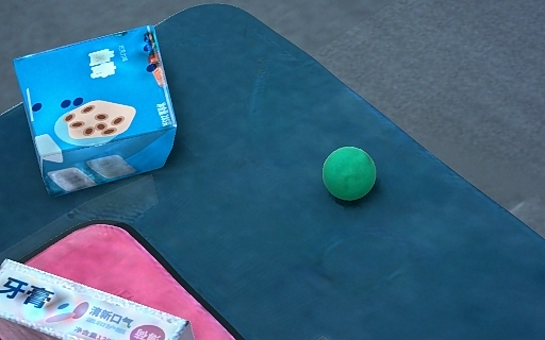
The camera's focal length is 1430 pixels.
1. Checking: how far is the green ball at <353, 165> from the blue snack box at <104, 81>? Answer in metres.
About 0.28 m, straight-line.
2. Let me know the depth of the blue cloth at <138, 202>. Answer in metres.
Estimated at 1.39 m.
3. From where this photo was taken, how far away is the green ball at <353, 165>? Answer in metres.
Approximately 1.33 m.
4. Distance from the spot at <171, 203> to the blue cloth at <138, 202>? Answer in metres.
Estimated: 0.03 m.
